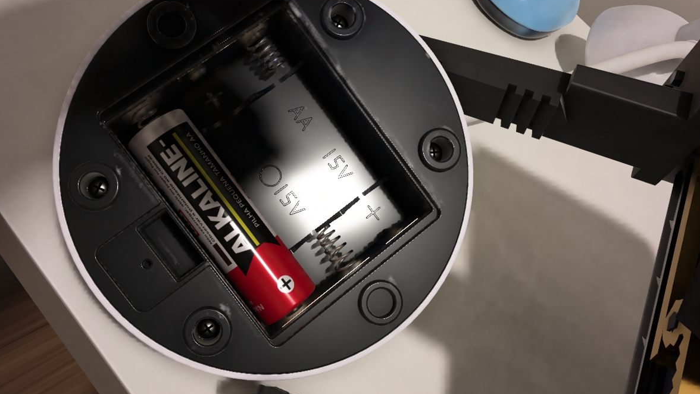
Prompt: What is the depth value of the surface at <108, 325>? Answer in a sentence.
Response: The camera's distance to the surface at <108, 325> comes out to 141 mm.

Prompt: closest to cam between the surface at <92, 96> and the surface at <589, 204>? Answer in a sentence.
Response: Checking the surface at <92, 96> against the surface at <589, 204>, the one with less depth is the surface at <92, 96>.

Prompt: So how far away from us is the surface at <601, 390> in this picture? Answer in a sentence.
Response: Along the camera's viewing axis, the surface at <601, 390> is 208 mm out.

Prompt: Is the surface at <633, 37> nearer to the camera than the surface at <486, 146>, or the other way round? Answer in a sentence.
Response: In the comparison between the surface at <486, 146> and the surface at <633, 37>, the closer to the camera is the surface at <486, 146>.

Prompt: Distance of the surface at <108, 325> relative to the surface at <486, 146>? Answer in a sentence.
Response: Measured in 3D, the distance from the surface at <486, 146> to the surface at <108, 325> is 173 mm.

